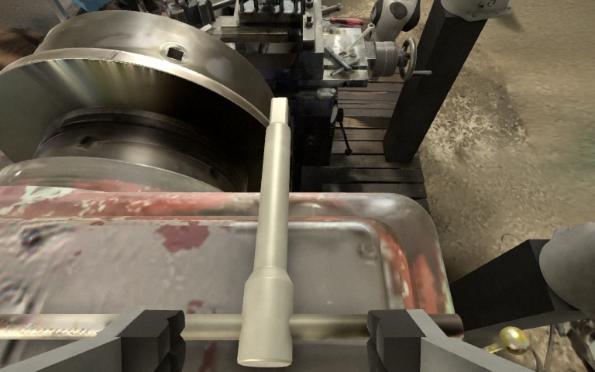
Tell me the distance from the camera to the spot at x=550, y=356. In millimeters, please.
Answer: 1344 mm.
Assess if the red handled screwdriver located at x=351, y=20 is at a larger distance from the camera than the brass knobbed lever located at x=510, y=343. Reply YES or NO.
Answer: YES.
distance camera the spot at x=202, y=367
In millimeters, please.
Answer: 159 mm.
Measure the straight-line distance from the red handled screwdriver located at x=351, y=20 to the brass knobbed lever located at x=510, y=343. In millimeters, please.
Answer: 962 mm.
